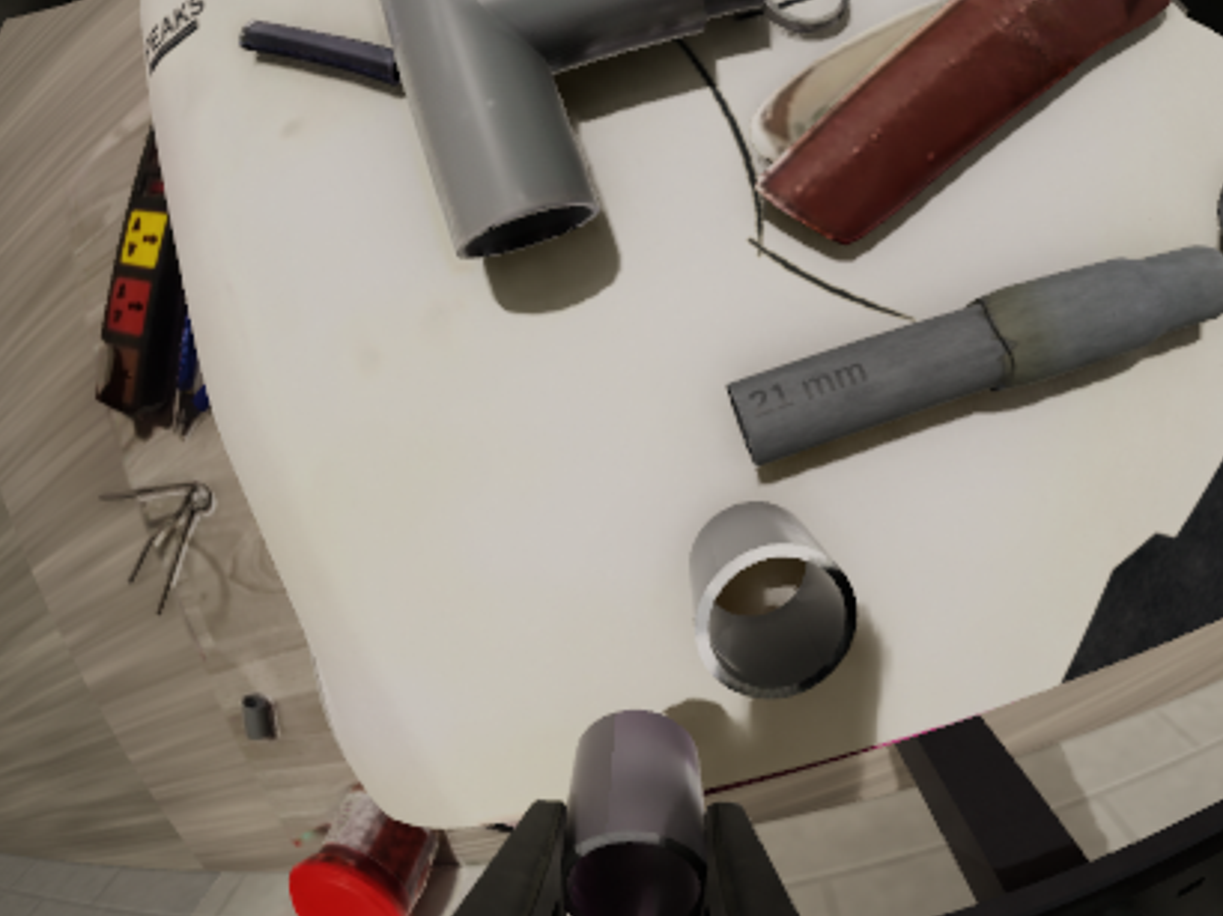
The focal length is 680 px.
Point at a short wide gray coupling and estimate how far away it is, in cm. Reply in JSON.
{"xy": [783, 645], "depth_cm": 16.0}
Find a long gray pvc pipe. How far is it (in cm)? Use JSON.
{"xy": [815, 404], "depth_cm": 14.5}
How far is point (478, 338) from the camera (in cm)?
16.3
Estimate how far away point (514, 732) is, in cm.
19.6
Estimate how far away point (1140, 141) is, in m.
0.141
